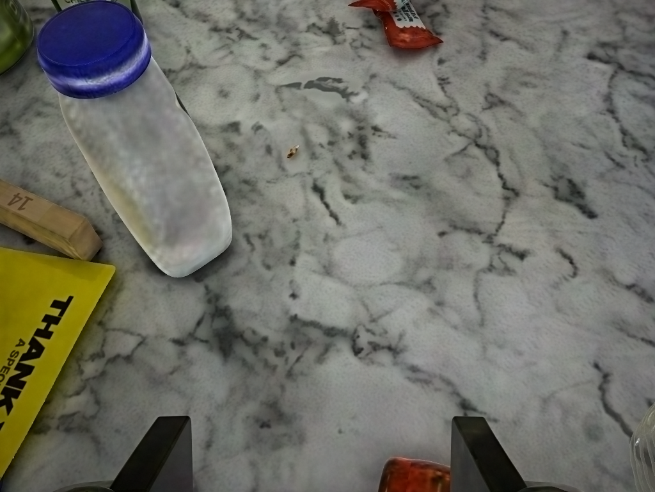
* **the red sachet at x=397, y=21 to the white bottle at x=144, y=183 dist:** 23 cm.
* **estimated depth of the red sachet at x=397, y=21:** 43 cm.
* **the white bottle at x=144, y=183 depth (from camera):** 28 cm.
